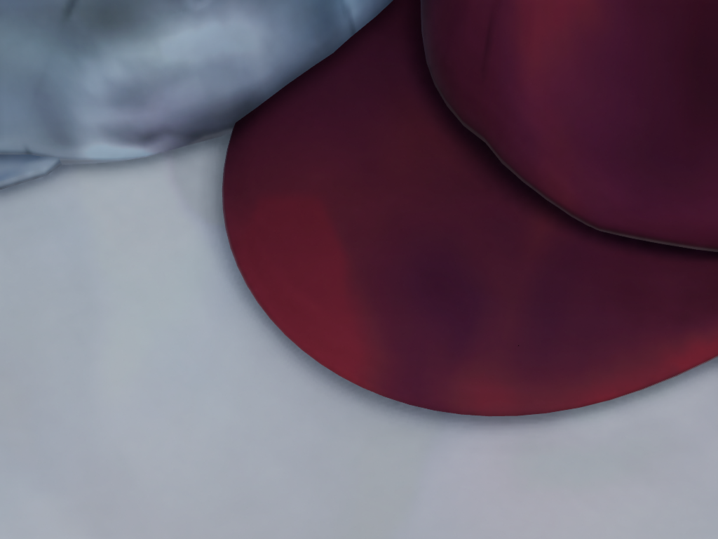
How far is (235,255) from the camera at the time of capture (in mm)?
602

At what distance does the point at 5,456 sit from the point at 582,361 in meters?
0.151

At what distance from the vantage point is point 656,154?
56.5 centimetres

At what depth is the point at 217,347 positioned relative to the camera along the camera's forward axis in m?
0.602

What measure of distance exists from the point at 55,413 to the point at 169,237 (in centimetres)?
5.8

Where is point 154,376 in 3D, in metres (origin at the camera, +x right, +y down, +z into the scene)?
(-0.054, 0.028, 0.600)

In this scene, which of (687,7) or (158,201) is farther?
(158,201)

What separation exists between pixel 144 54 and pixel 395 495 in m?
0.132

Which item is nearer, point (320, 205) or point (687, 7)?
point (687, 7)

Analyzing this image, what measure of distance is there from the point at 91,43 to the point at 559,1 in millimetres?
123

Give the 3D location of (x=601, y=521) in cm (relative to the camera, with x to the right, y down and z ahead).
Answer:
(6.0, 6.3, 56.8)

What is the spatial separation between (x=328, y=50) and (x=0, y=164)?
96 millimetres

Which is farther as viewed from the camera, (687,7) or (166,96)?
(166,96)

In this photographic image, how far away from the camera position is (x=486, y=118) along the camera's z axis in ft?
1.931

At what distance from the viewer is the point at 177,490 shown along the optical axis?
585 mm

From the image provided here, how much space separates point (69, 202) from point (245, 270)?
0.060 m

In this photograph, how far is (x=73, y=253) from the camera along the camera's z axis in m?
0.619

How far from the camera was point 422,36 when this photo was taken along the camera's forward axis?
0.614 m

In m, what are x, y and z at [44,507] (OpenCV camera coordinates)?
(-0.081, 0.061, 0.587)

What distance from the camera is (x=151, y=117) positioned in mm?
612

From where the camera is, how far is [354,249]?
23.28 inches
